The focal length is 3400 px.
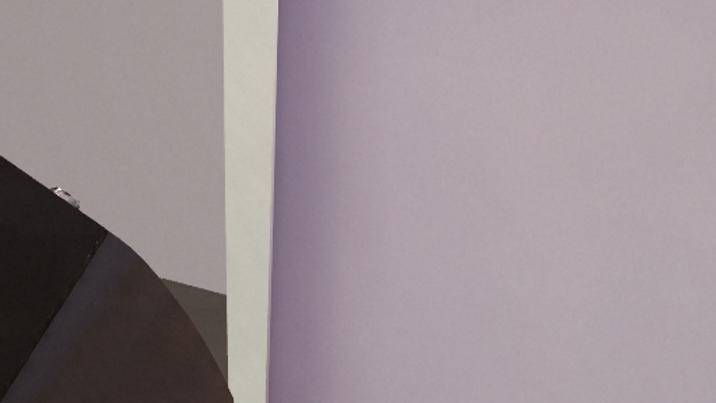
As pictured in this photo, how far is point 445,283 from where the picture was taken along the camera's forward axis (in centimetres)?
26.8

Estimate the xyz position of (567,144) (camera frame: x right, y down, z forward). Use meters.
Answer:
(0.016, -0.004, 0.258)

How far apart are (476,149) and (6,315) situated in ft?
0.51

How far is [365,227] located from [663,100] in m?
0.03

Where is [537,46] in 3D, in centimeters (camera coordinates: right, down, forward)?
(1.4, -1.2, 25.8)

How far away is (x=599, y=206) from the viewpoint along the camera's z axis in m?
0.26

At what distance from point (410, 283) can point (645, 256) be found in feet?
0.08

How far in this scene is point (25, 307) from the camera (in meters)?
0.41

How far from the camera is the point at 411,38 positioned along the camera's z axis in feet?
0.87

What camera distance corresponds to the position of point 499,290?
26.5 cm

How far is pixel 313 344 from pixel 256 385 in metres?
0.98

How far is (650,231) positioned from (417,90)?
24mm

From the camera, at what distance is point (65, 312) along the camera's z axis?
1.352 feet

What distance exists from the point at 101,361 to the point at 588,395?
0.543 ft

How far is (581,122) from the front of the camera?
0.842 ft

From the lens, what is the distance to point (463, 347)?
0.27 meters

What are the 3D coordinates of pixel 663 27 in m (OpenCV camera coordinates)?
(0.022, -0.013, 0.250)

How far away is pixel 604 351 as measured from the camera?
259 mm
